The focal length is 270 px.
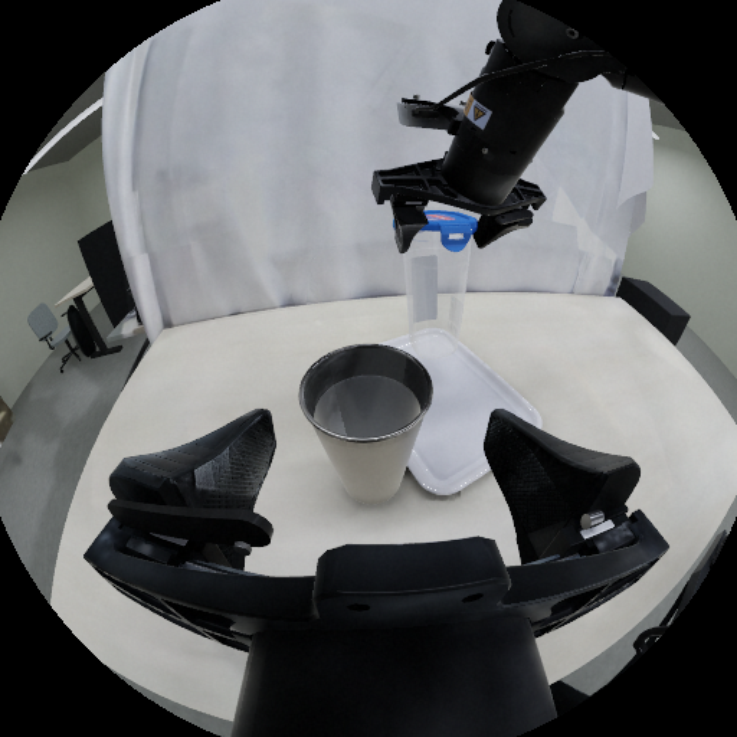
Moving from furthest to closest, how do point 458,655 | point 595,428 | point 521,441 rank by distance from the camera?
point 595,428
point 521,441
point 458,655

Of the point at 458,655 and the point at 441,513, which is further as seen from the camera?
the point at 441,513

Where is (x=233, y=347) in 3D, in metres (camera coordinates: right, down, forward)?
(-0.252, -0.039, 0.470)

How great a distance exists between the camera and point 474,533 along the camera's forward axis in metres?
0.22

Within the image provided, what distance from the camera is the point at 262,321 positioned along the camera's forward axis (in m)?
0.53

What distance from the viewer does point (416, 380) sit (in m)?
0.20

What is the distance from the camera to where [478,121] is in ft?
0.35

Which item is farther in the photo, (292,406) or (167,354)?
(167,354)

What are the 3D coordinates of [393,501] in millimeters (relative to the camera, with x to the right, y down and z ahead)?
(26, 137, 257)

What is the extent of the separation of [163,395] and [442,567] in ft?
1.68

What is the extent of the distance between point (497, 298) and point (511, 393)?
0.32 m

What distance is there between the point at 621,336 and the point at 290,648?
0.77m

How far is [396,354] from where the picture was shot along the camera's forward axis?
20.9 centimetres

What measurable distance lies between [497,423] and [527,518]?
4.3 centimetres

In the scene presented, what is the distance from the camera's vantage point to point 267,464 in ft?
0.36

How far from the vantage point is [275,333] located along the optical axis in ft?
1.63

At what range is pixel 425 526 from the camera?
23.5 cm
